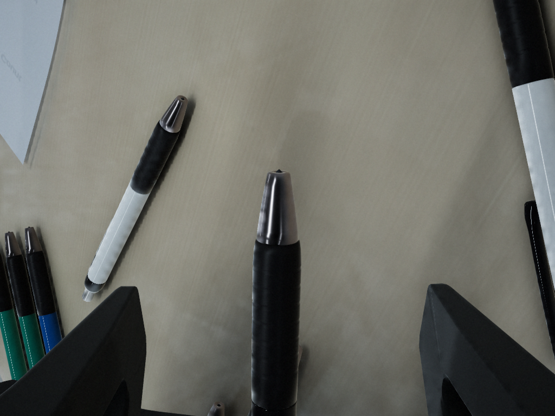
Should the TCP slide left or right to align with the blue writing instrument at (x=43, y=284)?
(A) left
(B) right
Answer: (A)
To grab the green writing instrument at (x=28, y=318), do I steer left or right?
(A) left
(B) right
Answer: (A)
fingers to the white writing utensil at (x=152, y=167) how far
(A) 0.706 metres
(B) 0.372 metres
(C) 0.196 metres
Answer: (C)
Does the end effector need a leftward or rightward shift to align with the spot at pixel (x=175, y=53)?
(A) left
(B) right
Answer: (A)
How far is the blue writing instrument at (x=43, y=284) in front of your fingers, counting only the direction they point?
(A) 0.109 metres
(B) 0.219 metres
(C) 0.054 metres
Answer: (B)
